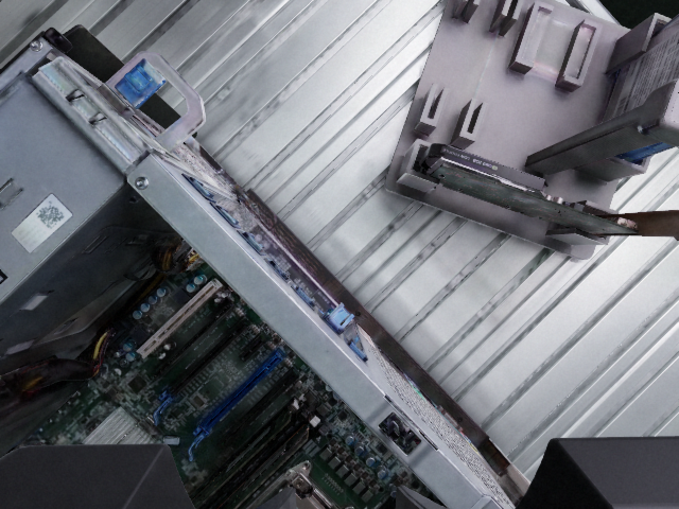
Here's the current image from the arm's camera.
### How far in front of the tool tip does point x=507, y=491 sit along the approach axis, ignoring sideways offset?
That'd be 11.4 centimetres.

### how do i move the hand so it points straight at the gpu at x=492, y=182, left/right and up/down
Correction is 10.9 centimetres right and 10.0 centimetres up.

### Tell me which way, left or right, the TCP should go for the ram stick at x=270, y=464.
The answer is left.

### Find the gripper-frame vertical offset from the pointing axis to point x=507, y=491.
The TCP, moving up or down in the gripper frame to center on point x=507, y=491, needs to go 13.8 centimetres down.

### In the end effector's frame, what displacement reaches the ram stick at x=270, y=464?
Shift 5.8 centimetres left, 12.4 centimetres down and 12.9 centimetres forward.

